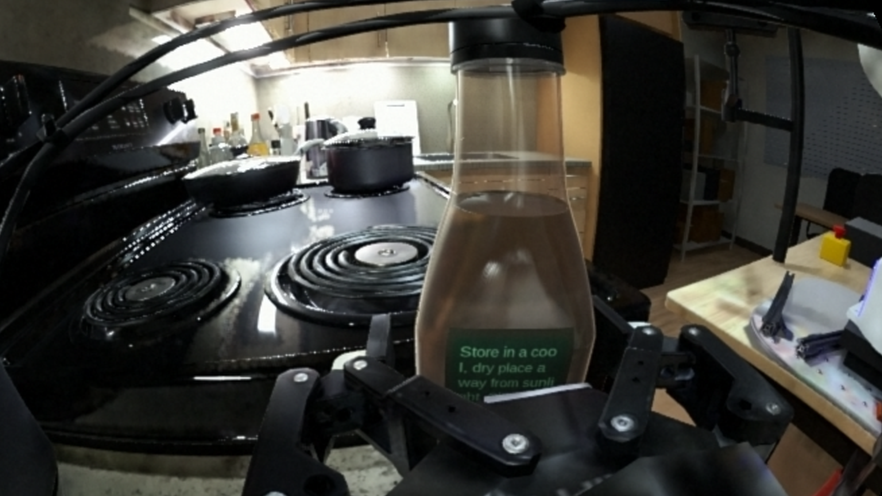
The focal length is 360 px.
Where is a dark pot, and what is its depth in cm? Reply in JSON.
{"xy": [398, 169], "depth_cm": 67.9}
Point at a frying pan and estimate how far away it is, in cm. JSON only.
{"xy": [255, 189], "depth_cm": 61.9}
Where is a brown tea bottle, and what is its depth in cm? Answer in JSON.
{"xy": [487, 266], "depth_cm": 10.7}
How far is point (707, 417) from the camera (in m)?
0.08
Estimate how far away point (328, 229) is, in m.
0.48
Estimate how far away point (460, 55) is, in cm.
9.9
